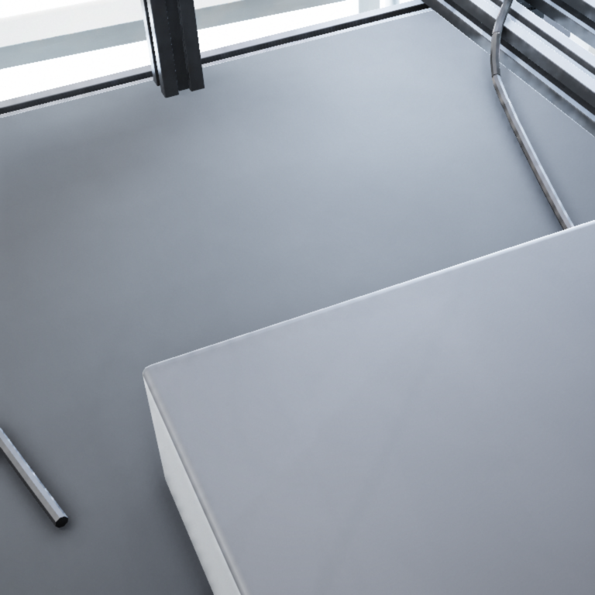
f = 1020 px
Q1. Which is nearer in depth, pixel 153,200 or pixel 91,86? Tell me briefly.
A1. Should be pixel 153,200.

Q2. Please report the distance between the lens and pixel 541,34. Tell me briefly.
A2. Looks like 0.724m.

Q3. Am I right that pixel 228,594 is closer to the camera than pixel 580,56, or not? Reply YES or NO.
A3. YES

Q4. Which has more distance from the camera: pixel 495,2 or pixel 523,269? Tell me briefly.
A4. pixel 495,2

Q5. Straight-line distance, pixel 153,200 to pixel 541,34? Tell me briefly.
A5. I'd say 0.306m.

